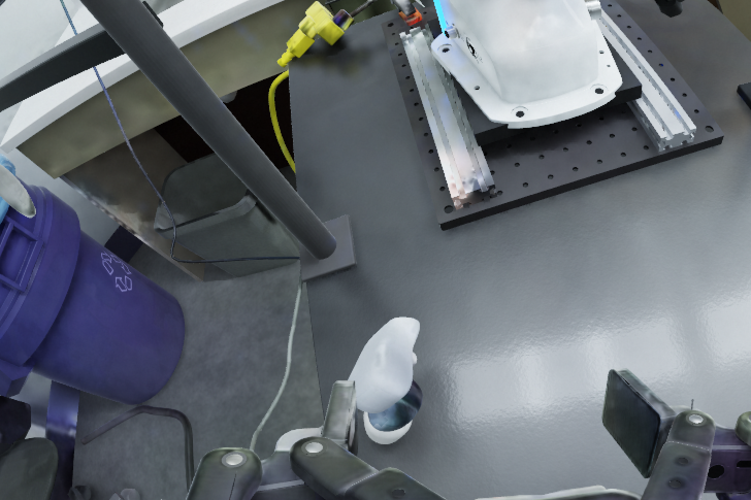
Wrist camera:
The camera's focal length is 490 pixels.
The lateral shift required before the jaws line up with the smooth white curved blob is 3.4 cm to the left.
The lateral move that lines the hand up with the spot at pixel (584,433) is 11.6 cm to the right.
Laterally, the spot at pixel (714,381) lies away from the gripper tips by 22.1 cm to the right.
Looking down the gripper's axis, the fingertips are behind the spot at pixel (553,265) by 24.0 cm.
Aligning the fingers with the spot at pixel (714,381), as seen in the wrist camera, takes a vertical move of 7.9 cm down.
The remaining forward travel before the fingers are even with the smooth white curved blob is 8.9 cm.
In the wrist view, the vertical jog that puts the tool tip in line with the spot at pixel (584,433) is 11.9 cm down.
